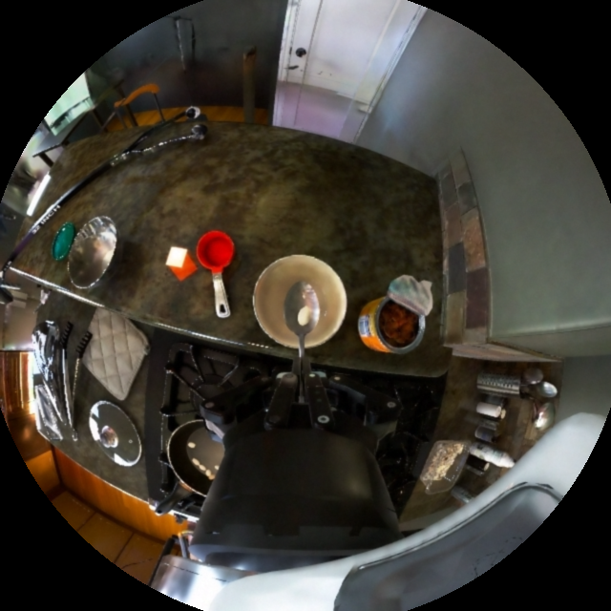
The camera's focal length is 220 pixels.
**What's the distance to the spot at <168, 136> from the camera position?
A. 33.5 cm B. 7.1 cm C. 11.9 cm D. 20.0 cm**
A.

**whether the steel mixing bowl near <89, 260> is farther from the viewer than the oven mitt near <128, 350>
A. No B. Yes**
A.

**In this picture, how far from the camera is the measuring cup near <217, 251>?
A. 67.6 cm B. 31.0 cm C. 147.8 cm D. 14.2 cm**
B.

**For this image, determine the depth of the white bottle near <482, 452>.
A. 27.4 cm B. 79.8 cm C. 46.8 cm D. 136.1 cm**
C.

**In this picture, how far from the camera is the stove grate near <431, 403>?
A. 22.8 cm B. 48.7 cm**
B.

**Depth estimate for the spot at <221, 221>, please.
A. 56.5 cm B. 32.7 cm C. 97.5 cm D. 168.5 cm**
B.

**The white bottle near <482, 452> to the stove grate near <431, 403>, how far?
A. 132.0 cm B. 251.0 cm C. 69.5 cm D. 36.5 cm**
D.

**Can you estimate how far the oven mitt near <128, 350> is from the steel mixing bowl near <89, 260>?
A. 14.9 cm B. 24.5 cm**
B.

